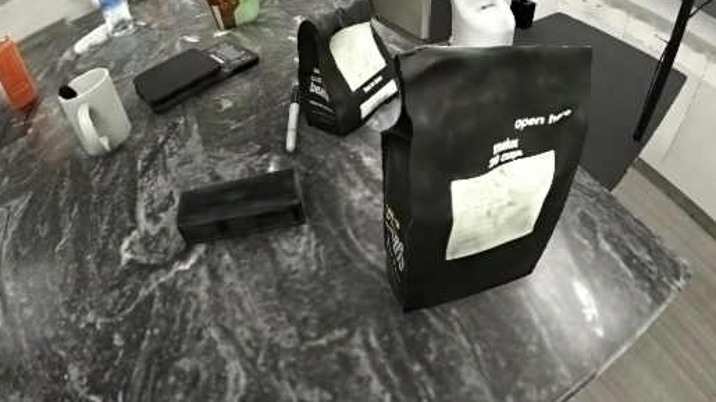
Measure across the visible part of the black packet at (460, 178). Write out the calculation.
Actual size ≈ 12.7 cm
Opposite edges: (382, 179), (574, 177)
Size in the image = √((574 - 382)² + (179 - 177)²) = 192 px
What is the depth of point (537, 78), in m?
0.209
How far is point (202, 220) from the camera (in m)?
0.330
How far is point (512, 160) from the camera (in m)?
0.235
